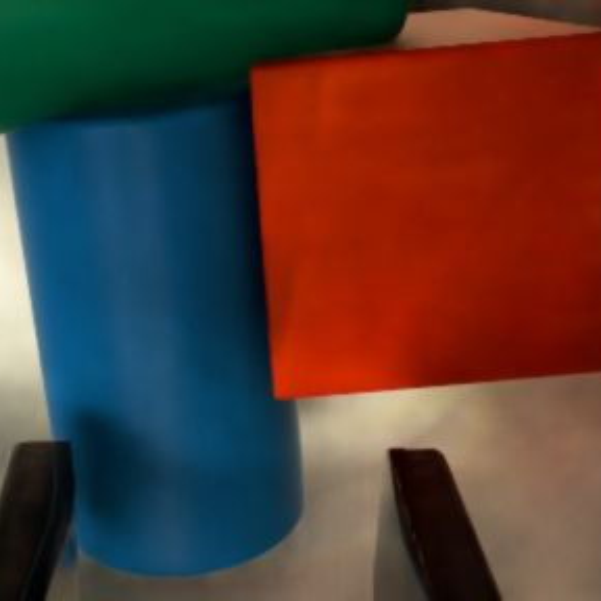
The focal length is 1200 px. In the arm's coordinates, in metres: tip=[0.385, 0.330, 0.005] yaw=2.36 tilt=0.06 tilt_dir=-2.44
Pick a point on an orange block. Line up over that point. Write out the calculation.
Orange block: at (403, 215)
Going straight down, the gripper lands at: (226, 488)
Offset right in the image ≈ 0.021 m
Offset up in the image ≈ 0.033 m
Image right, in the arm's axes = (cos(yaw), sin(yaw)) = (cos(2.36), sin(2.36)) = (-0.710, 0.704)
Image up, in the arm's axes = (-sin(yaw), cos(yaw)) = (-0.704, -0.710)
Move = offset right · image right + offset up · image up = 0.021 · (-0.710, 0.704) + 0.033 · (-0.704, -0.710) = (-0.038, -0.009) m
Target = tip + move = (0.385, 0.330) + (-0.038, -0.009) = (0.347, 0.321) m
Distance to move = √((-0.038)² + (-0.009)²) = 0.039 m
Lined up already (within 0.02 m)? 0.039 ≥ 0.02, so no
